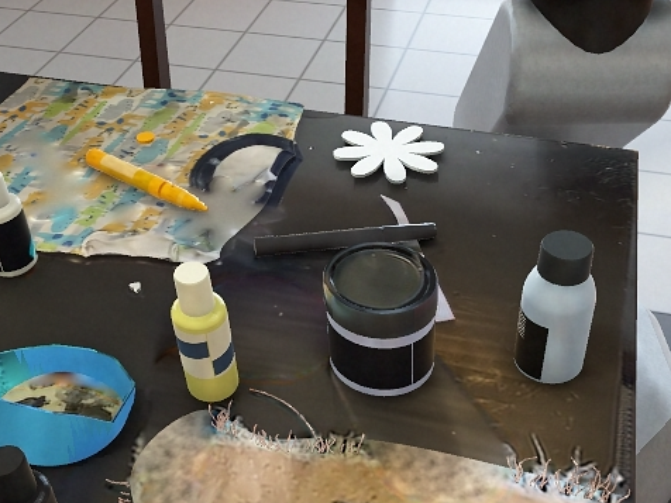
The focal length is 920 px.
Tell me how far into the scene the spot at pixel (226, 271) sits, measured from the camera. (in mm) Just the number. 701
How much distance separates the camera from the blue bowl at (23, 409), in mm? Just the number. 540
Calculate the distance from the spot at pixel (365, 61) to the spot at pixel (40, 89). (in mm) Just the number. 531
How far is the spot at pixel (615, 66) from where the picture was taken, in mm? Just the number. 917
